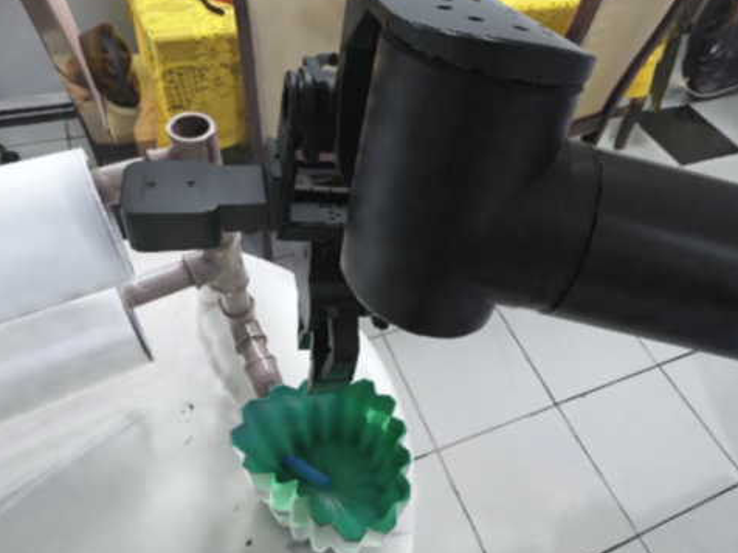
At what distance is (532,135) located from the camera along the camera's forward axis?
18.5 cm

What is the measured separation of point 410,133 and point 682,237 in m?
0.11

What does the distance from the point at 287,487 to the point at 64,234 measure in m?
0.23

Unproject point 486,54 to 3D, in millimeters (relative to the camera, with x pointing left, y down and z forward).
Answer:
(-36, -67, 168)

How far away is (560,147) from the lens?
208 mm

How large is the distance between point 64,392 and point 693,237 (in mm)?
456

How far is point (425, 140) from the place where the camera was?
18.8 cm

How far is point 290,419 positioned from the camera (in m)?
0.51

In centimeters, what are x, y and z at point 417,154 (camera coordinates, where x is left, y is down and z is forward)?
(-1.7, -4.2, 19.2)

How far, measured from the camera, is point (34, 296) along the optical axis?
374 mm

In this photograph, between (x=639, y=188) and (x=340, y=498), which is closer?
(x=639, y=188)

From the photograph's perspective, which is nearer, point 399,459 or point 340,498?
point 399,459

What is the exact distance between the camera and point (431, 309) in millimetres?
224

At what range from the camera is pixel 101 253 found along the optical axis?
14.77 inches

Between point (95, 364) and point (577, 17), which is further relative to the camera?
point (577, 17)

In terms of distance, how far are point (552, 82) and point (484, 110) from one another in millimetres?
23

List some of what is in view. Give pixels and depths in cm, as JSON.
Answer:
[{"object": "green pot", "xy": [309, 453], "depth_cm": 53.3}, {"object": "brown pipe stand", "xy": [213, 268], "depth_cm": 49.0}, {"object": "white roll", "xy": [42, 257], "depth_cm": 36.1}]

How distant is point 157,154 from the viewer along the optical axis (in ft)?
1.30
